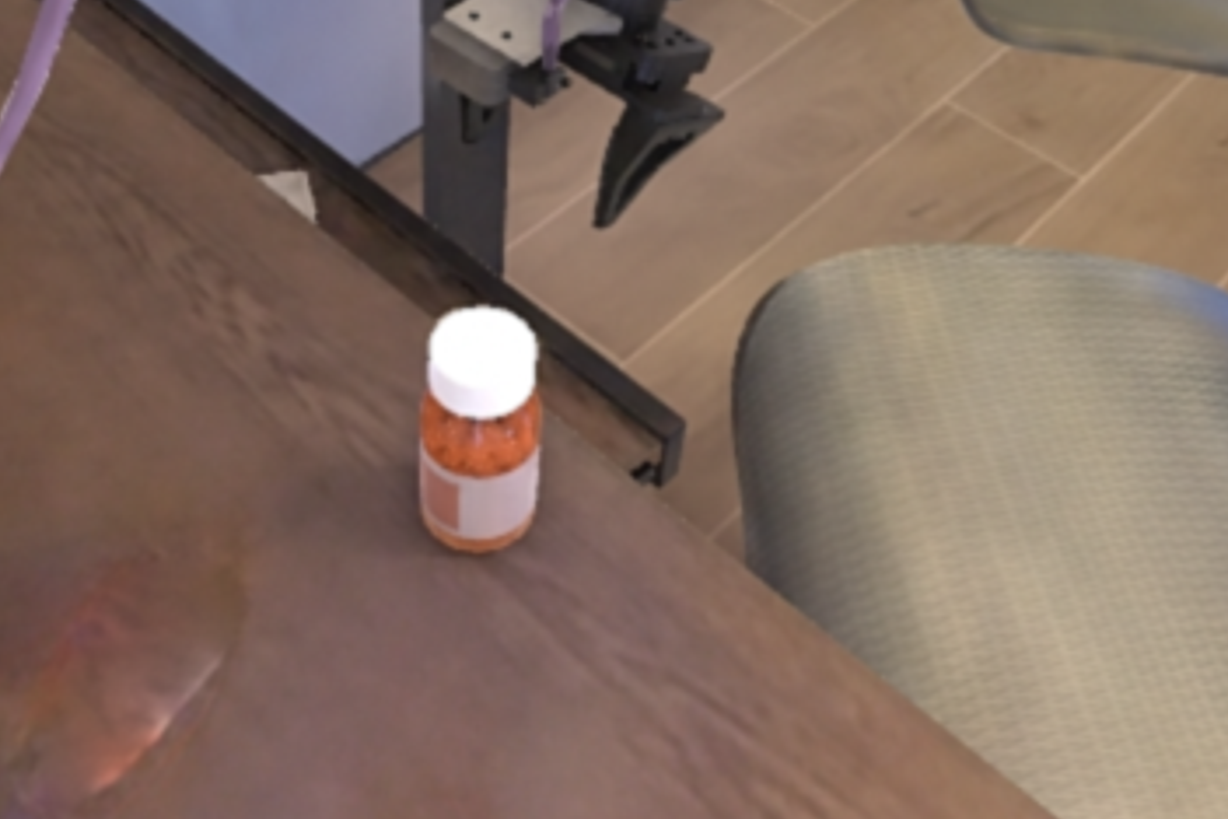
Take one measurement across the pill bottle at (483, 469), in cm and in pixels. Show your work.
True size ≈ 4.6 cm
Endpoints: (419, 469), (537, 469)
Size in pixels = 537 - 419 = 118 px
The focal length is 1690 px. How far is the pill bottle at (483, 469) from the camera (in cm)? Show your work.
Distance = focal length × true size / size in pixels = 1690 × 4.6 / 118 = 65.9 cm
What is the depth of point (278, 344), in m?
0.750
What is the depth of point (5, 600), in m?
0.648
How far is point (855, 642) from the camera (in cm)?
102.7
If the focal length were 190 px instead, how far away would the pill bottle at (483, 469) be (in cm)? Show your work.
Distance = focal length × true size / size in pixels = 190 × 4.6 / 118 = 7.4 cm
